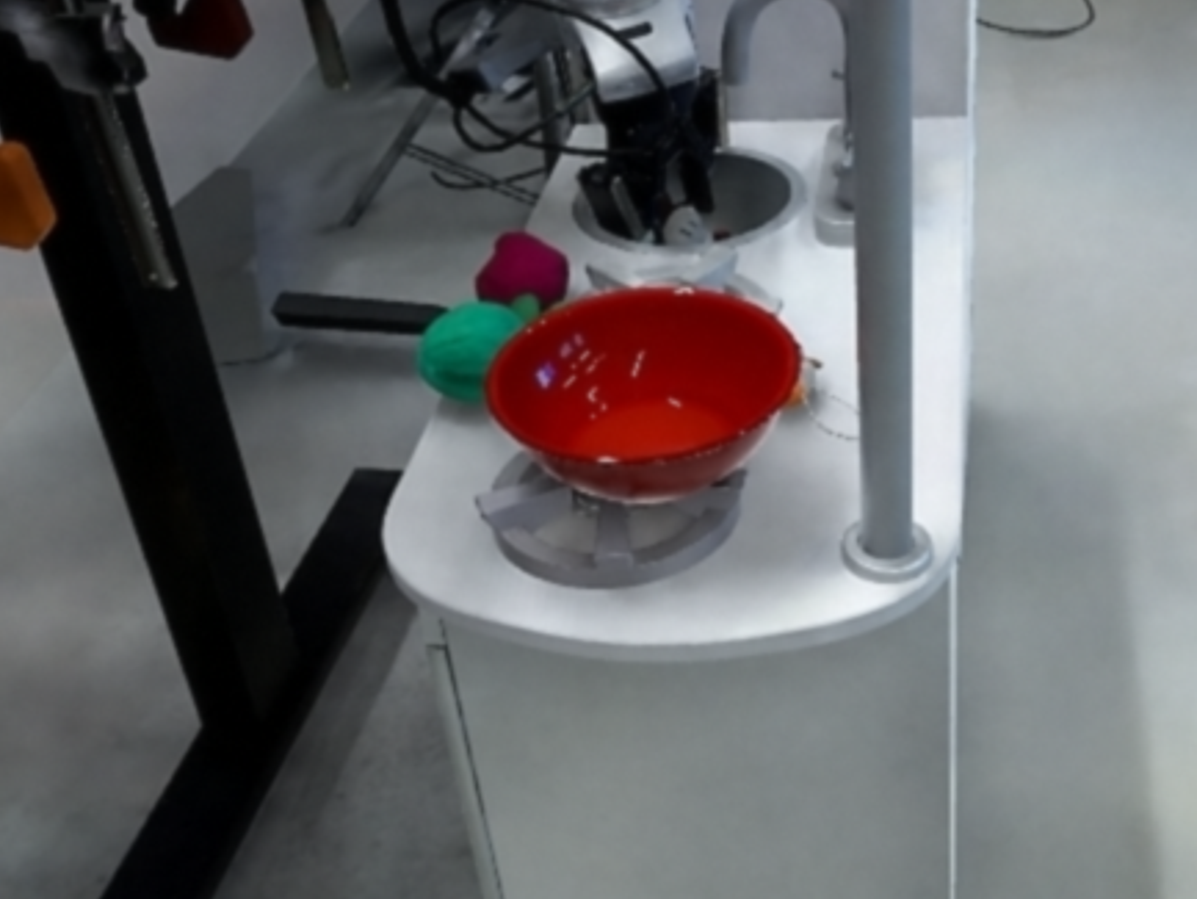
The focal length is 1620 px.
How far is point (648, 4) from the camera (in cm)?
100.0
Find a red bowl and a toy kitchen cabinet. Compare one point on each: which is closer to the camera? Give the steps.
Red bowl: pixel (568, 405), depth ≈ 86.1 cm
Toy kitchen cabinet: pixel (482, 845), depth ≈ 100.0 cm
Depths: 86.1 < 100.0
Closer: red bowl
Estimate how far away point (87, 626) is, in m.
1.488
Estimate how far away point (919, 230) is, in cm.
106.2
